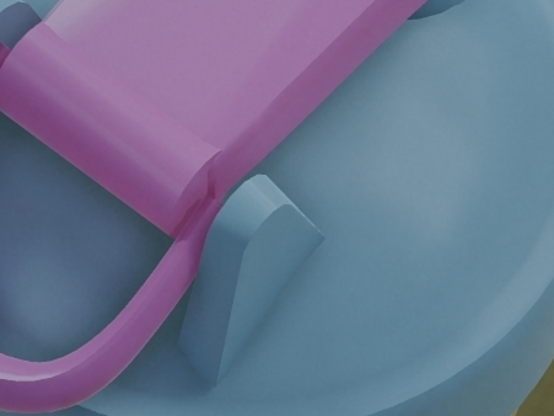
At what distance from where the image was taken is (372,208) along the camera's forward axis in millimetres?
390

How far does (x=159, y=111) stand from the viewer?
37.6 centimetres

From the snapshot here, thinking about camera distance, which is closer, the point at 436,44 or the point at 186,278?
the point at 186,278

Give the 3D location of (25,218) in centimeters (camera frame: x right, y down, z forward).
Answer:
(-2.9, 0.1, 39.0)

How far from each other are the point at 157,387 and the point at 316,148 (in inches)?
1.29

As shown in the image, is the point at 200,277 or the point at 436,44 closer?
the point at 200,277

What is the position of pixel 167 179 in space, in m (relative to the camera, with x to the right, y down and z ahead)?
(-0.012, -0.003, 0.372)

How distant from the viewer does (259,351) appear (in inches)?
15.18

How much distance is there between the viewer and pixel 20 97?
380 mm

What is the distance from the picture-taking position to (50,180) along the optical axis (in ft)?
1.281

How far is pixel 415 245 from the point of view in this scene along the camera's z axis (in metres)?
0.391

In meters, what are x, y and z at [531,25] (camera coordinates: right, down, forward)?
(0.031, -0.022, 0.414)

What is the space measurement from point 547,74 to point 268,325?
0.166 feet

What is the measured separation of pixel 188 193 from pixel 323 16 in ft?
0.084

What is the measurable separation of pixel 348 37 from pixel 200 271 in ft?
0.101

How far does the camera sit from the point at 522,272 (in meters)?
0.397

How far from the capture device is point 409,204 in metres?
0.391

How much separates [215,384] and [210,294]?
0.042 feet

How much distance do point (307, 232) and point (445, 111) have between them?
0.026 meters

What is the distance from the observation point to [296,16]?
14.97 inches
